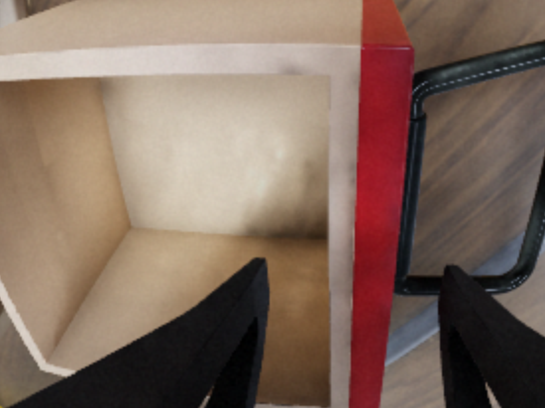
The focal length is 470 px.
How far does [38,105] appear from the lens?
14.5 cm

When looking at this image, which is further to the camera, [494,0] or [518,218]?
[518,218]

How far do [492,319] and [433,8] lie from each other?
0.116 metres

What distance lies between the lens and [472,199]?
0.606ft

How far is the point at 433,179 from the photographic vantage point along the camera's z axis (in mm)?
183

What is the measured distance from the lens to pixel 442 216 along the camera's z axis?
0.192 m

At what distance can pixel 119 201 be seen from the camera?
21.0cm

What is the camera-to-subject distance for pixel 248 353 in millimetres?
103

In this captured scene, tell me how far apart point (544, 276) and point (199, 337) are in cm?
19.4

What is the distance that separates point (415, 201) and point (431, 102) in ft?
0.165

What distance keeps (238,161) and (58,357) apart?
106 millimetres

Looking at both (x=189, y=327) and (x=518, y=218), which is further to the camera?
(x=518, y=218)

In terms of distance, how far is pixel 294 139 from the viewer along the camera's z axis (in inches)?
7.16

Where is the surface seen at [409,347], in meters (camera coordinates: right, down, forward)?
(0.073, 0.081, 0.241)

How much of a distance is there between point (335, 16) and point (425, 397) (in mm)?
250

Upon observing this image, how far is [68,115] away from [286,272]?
0.105 m

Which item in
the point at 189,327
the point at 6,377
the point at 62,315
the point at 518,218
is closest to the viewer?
the point at 189,327

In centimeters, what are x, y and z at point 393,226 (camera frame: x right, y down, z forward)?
(2.5, 0.5, 9.3)

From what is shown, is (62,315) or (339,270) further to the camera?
(62,315)

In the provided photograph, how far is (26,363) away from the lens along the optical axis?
1.087ft

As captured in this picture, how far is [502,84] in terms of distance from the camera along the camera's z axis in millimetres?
156

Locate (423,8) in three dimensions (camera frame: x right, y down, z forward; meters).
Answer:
(0.051, -0.068, 0.147)

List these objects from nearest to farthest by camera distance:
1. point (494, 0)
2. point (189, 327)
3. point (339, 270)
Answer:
point (189, 327) < point (339, 270) < point (494, 0)
